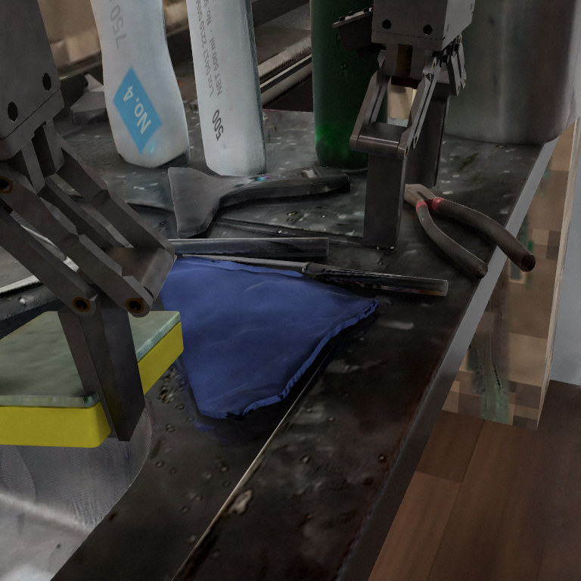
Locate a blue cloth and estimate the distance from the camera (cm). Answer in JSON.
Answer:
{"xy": [293, 320], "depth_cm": 50.5}

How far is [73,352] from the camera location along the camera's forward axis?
0.265 meters

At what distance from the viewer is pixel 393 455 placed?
39.9 centimetres

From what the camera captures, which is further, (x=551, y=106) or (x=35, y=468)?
(x=551, y=106)

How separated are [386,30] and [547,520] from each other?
1360 millimetres

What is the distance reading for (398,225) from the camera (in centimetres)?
45.3

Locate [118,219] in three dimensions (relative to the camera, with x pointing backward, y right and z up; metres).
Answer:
(-0.254, -0.058, 0.024)

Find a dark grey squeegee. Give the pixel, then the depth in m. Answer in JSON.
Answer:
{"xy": [195, 214], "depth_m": 0.650}

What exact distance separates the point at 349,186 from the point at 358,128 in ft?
0.961

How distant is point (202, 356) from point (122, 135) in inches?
15.15

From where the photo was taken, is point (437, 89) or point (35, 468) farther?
point (35, 468)

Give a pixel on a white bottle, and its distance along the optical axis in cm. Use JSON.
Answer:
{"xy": [134, 71], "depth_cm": 74.8}

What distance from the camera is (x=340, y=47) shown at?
68.5 cm

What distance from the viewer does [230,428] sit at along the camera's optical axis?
0.459 meters

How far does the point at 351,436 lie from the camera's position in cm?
41.3

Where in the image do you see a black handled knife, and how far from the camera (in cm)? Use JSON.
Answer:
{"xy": [362, 279], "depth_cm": 54.2}

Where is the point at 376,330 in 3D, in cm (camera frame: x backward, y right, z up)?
(-50.2, 5.8, -2.7)

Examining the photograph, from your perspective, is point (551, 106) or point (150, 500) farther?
point (551, 106)

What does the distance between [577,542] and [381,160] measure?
1.297 metres

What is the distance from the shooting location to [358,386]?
451 millimetres

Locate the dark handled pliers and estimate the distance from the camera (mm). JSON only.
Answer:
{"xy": [421, 196], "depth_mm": 653}

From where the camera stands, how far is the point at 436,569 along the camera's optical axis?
4.734 ft
